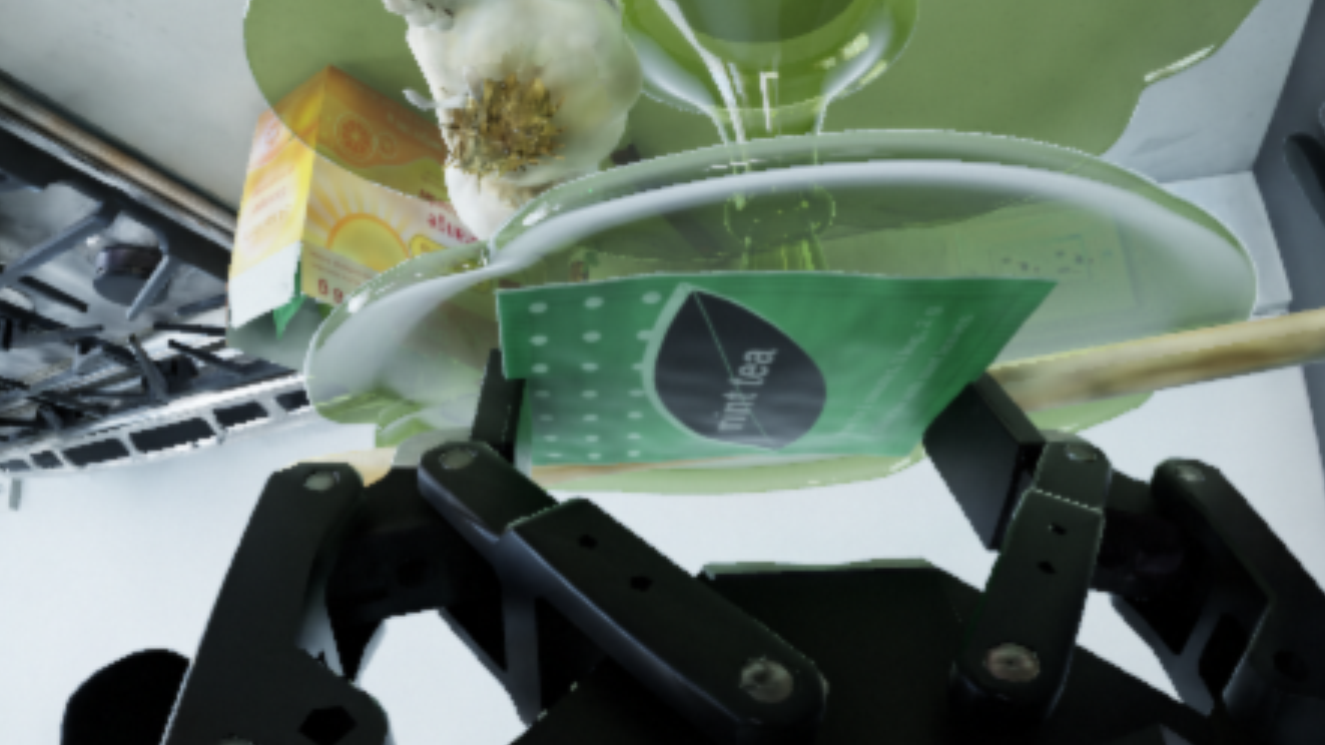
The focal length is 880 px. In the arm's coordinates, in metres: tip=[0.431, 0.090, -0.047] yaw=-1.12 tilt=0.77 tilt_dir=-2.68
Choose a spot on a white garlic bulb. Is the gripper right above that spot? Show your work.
White garlic bulb: at (539, 106)
Going straight down, the gripper lands at: (727, 342)
Error right in the image ≈ -0.039 m
Error up in the image ≈ 0.010 m
Image right, in the arm's axes = (cos(yaw), sin(yaw)) = (cos(-1.12), sin(-1.12)) = (0.436, -0.900)
Image up, in the arm's axes = (-sin(yaw), cos(yaw)) = (0.900, 0.436)
Move = error right × image right + error up × image up = -0.039 × (0.436, -0.900) + 0.010 × (0.900, 0.436) = (-0.008, 0.039) m
New position = tip + move = (0.431, 0.090) + (-0.008, 0.039) = (0.423, 0.129) m
Length of the move = √((-0.008)² + 0.039²) = 0.040 m
Lined up (within 0.02 m)? 0.040 ≥ 0.02, so no
